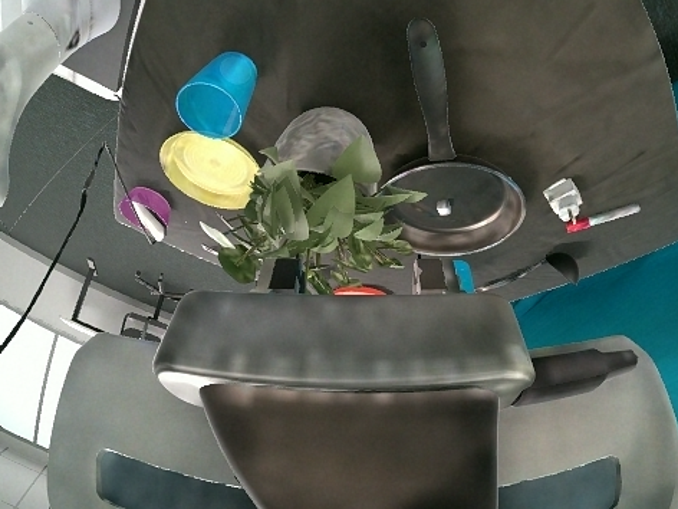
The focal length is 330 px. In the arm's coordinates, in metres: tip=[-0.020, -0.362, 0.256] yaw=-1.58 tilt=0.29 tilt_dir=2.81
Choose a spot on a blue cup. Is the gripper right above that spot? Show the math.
Blue cup: pixel (210, 91)
Going straight down, the gripper lands at: (389, 12)
Error right in the image ~ -0.202 m
Error up in the image ~ -0.078 m
Image right, in the arm's axes = (cos(yaw), sin(yaw)) = (cos(-1.58), sin(-1.58)) = (-0.009, -1.000)
Image up, in the arm's axes = (-sin(yaw), cos(yaw)) = (1.000, -0.009)
Move = error right * image right + error up * image up = -0.202 * (-0.009, -1.000) + (-0.078) * (1.000, -0.009) = (-0.076, 0.203) m
New position = tip + move = (-0.020, -0.362) + (-0.076, 0.203) = (-0.096, -0.159) m
Distance to move = sqrt((-0.076)**2 + 0.203**2) = 0.217 m
Lined up (within 0.02 m)? 0.217 >= 0.02, so no
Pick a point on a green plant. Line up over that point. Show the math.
Green plant: pixel (309, 160)
Going straight down, the gripper lands at: (389, 12)
Error right in the image ~ -0.064 m
Error up in the image ~ -0.101 m
Image right, in the arm's axes = (cos(yaw), sin(yaw)) = (cos(-1.58), sin(-1.58)) = (-0.009, -1.000)
Image up, in the arm's axes = (-sin(yaw), cos(yaw)) = (1.000, -0.009)
Move = error right * image right + error up * image up = -0.064 * (-0.009, -1.000) + (-0.101) * (1.000, -0.009) = (-0.100, 0.065) m
New position = tip + move = (-0.020, -0.362) + (-0.100, 0.065) = (-0.120, -0.297) m
Distance to move = sqrt((-0.100)**2 + 0.065**2) = 0.119 m
Lined up already (within 0.02 m)? 0.119 >= 0.02, so no
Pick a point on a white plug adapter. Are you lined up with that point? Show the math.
White plug adapter: pixel (559, 202)
Going straight down, the gripper lands at: (389, 12)
Error right in the image ~ 0.268 m
Error up in the image ~ -0.229 m
Image right, in the arm's axes = (cos(yaw), sin(yaw)) = (cos(-1.58), sin(-1.58)) = (-0.009, -1.000)
Image up, in the arm's axes = (-sin(yaw), cos(yaw)) = (1.000, -0.009)
Move = error right * image right + error up * image up = 0.268 * (-0.009, -1.000) + (-0.229) * (1.000, -0.009) = (-0.231, -0.266) m
New position = tip + move = (-0.020, -0.362) + (-0.231, -0.266) = (-0.251, -0.628) m
Distance to move = sqrt((-0.231)**2 + (-0.266)**2) = 0.352 m
Lined up (within 0.02 m)? 0.352 >= 0.02, so no
